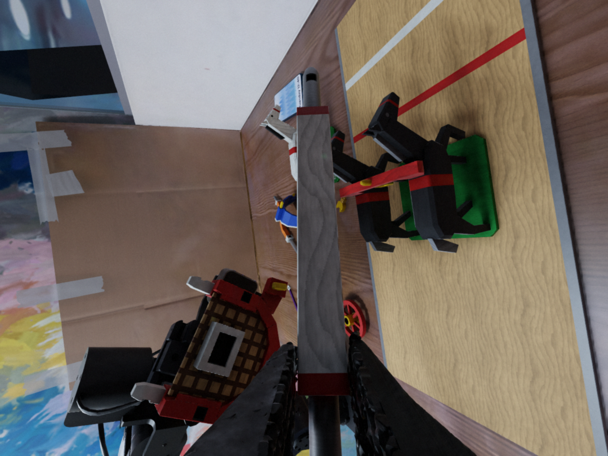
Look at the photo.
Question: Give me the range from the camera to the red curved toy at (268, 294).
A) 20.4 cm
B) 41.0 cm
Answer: A

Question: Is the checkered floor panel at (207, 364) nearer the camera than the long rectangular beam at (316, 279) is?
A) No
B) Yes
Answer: A

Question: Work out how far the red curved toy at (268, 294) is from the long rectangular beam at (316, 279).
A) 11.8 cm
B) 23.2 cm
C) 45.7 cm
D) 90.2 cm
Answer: A

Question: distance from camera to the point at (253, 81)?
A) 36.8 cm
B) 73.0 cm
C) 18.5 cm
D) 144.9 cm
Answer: B

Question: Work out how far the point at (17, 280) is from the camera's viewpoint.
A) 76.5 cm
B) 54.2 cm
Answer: A

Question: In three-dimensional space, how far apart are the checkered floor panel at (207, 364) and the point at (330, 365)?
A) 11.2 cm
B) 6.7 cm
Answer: A

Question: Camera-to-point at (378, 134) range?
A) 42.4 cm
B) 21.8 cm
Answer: B

